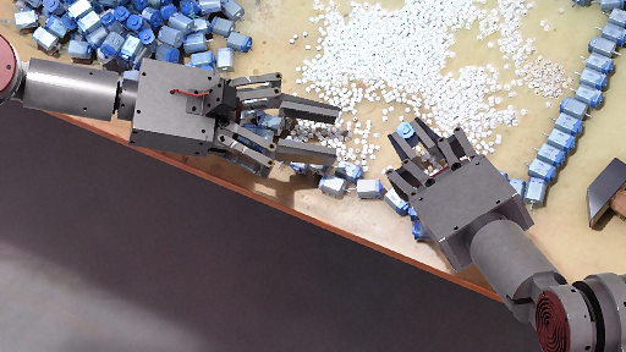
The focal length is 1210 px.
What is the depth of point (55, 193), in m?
2.211
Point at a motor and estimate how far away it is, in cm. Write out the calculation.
Location: (404, 128)
Edges: (399, 124), (417, 142)
Size in pixels = √((417 - 399)² + (142 - 124)²) = 25 px
True size ≈ 2.7 cm
Depth = focal length × true size / size in pixels = 1210 × 2.7 / 25 = 130.7 cm
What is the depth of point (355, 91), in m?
1.338
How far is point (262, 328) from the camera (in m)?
2.033
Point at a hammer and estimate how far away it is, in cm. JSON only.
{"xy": [598, 198], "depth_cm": 121.4}
